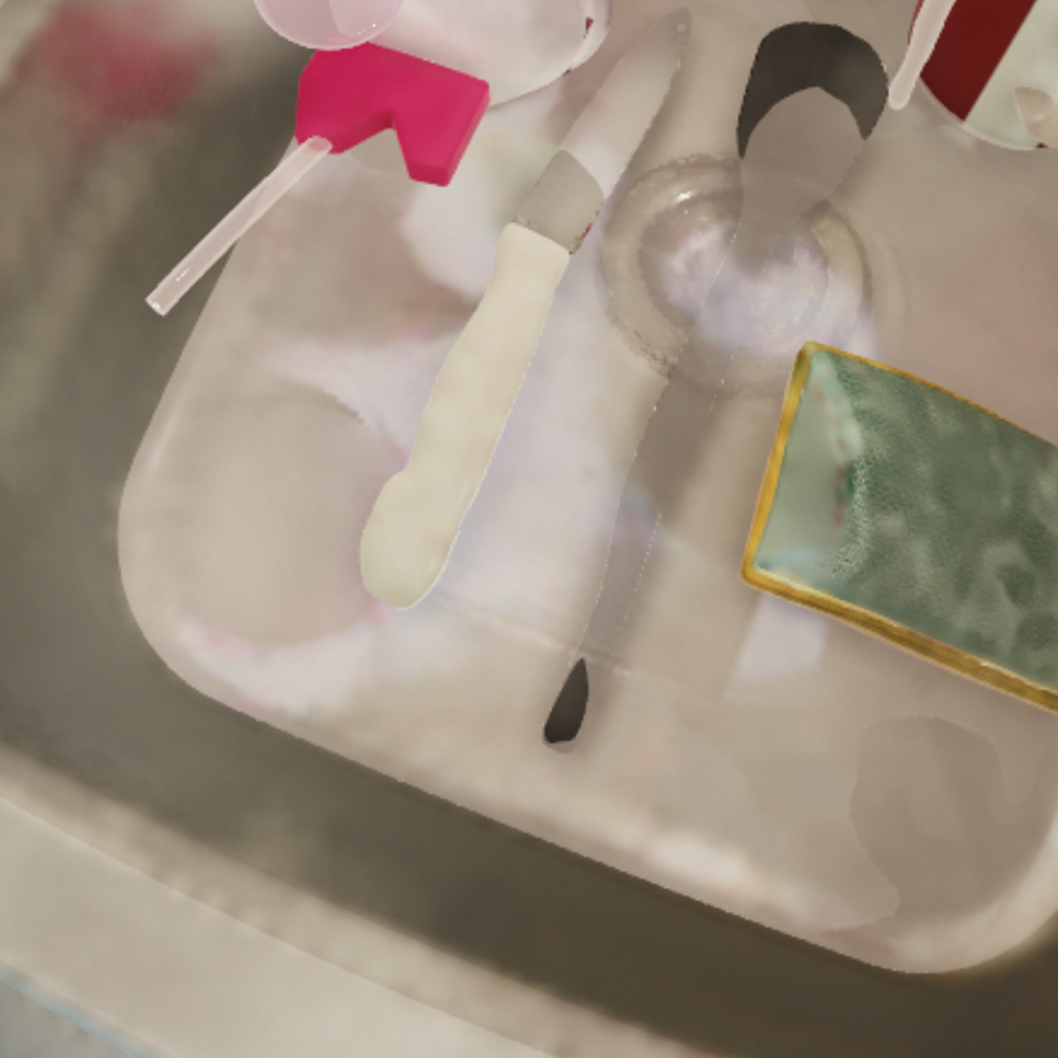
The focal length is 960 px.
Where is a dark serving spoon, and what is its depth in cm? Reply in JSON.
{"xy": [802, 56], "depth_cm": 26.2}
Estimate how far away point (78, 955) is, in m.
0.139
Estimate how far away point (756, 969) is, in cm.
20.3
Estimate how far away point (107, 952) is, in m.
0.138
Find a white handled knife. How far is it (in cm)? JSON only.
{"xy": [562, 209], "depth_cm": 26.7}
